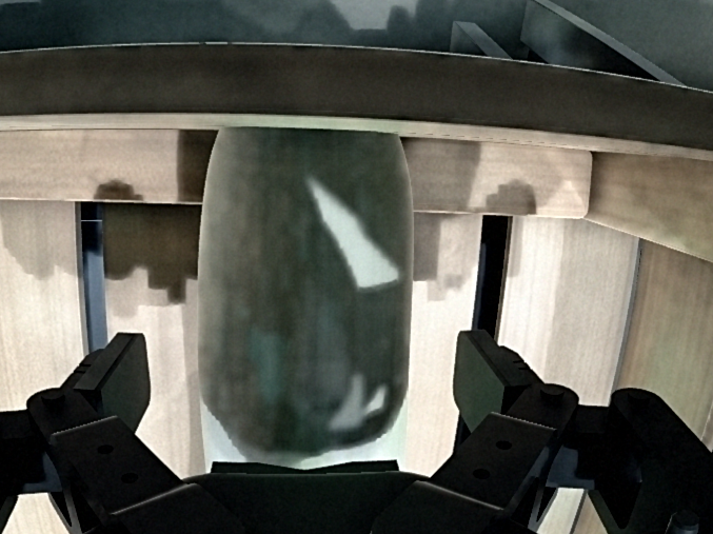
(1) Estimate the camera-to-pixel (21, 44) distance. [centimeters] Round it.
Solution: 49 centimeters
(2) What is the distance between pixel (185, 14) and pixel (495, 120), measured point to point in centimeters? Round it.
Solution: 54 centimeters
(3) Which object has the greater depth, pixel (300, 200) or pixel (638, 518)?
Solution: pixel (300, 200)
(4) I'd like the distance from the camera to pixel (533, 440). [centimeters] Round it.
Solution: 8 centimeters
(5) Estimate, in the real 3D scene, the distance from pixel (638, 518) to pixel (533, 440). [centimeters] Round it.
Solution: 3 centimeters
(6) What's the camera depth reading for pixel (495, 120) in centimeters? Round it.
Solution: 5 centimeters
